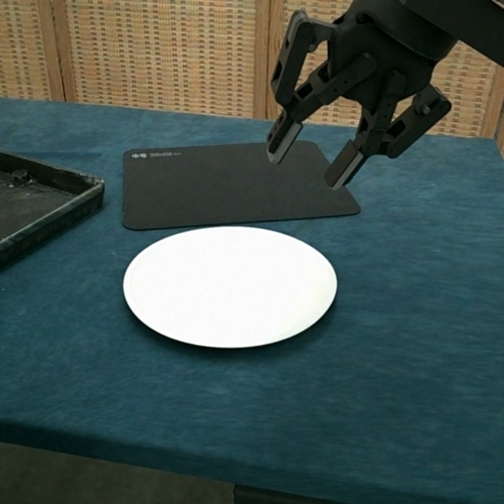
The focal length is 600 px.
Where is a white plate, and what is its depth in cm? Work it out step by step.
Position in the image: (252, 275)
Edge pixels: (123, 287), (336, 287)
Apparent span = 336 - 123 = 213 px
True span: about 20.6 cm
Distance from the camera = focal length * true span / apparent span = 600 * 20.6 / 213 = 58.0 cm
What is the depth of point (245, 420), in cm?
46.4
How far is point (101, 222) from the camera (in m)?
0.721
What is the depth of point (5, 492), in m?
1.223
